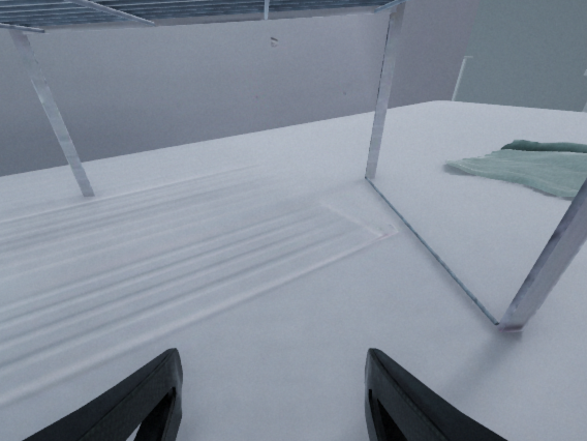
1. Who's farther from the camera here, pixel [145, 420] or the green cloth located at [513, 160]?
green cloth located at [513, 160]
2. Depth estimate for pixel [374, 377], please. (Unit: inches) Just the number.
3.1
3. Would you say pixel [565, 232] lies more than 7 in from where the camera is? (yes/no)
No
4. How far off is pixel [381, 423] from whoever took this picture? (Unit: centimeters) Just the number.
7.7
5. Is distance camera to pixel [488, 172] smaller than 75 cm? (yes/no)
Yes
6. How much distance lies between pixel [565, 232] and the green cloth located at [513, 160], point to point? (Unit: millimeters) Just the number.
304
